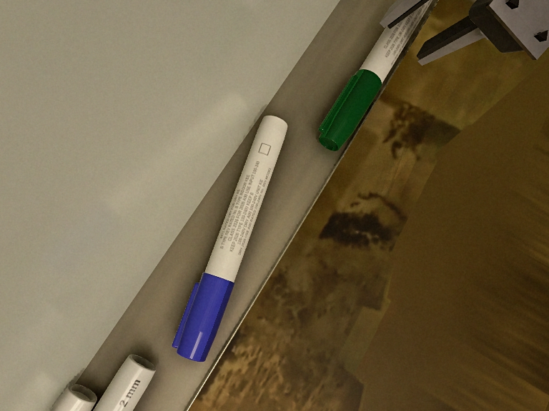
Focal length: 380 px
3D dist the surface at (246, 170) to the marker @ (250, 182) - 0.3 inches
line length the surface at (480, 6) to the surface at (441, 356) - 40.2 inches
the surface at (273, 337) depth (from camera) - 38.5 inches
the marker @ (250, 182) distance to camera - 8.2 inches
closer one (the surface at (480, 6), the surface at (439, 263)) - the surface at (480, 6)
